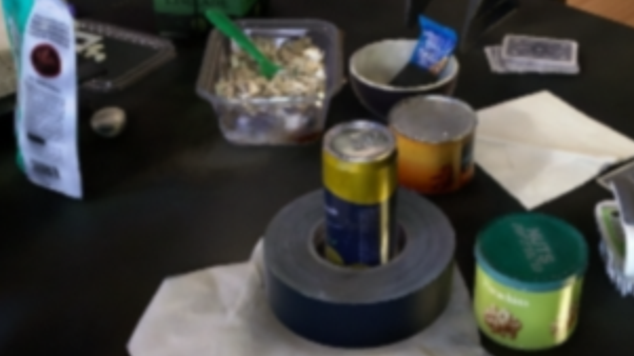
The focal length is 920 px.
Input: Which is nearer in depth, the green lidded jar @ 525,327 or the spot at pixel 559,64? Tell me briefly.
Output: The green lidded jar @ 525,327.
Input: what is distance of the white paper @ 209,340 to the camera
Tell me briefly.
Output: Its depth is about 28.5 in.
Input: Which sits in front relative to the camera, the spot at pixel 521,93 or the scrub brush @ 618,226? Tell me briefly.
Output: The scrub brush @ 618,226 is in front.
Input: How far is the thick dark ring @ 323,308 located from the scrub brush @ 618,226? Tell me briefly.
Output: The distance is about 10.7 in.
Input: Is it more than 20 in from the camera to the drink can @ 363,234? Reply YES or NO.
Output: YES
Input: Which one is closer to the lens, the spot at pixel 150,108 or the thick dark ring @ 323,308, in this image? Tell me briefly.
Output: Pretty sure it's the thick dark ring @ 323,308.
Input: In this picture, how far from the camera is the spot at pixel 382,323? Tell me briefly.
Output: About 27.5 in from the camera.
